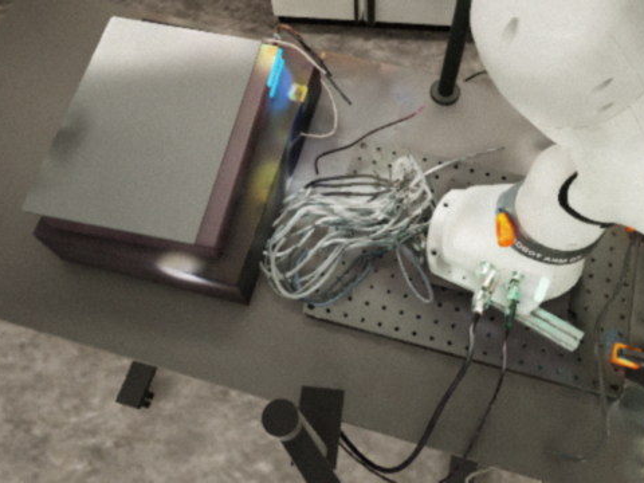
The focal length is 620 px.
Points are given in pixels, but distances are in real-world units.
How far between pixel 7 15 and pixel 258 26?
1329 millimetres

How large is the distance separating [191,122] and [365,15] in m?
1.51

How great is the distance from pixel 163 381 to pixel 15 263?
986 mm

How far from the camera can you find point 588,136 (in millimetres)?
434

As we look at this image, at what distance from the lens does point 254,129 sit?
0.89m

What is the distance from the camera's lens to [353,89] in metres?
1.07

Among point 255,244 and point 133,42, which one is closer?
point 255,244

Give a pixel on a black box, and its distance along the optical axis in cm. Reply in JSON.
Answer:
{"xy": [251, 228], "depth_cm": 86.9}

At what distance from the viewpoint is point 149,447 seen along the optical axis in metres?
1.81

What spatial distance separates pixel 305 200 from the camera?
0.96 m

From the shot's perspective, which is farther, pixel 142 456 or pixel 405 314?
pixel 142 456

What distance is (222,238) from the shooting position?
83.6 cm

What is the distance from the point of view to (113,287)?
948 mm

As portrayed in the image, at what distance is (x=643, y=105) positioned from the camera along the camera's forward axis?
41.1 centimetres

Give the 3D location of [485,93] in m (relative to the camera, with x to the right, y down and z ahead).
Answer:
(0.278, -0.252, 1.048)

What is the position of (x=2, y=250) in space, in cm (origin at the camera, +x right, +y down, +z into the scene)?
(-48.8, 1.3, 98.5)

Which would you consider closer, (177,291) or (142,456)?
(177,291)

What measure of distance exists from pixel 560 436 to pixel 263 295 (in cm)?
45.6
